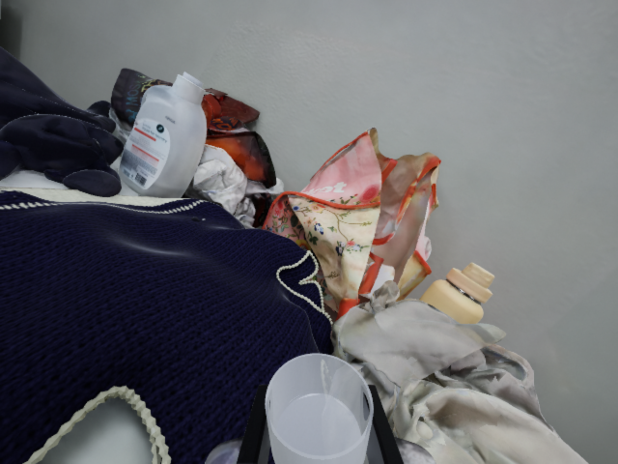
(1) How long would the white laundry detergent jug seen at <177, 134> be if I held it up to a ruler?
1) 22.6 inches
2) 10.9 inches
Solution: 2
(2) i need the depth for the white laundry detergent jug seen at <177, 134>
1) 20.2 inches
2) 29.5 inches
3) 63.4 inches
4) 43.3 inches
Solution: 1
(3) Tell me how far into the scene the white crumpled cloth seen at <210, 171> sits, measured from the camera.
1) 23.1 inches
2) 36.0 inches
Solution: 1
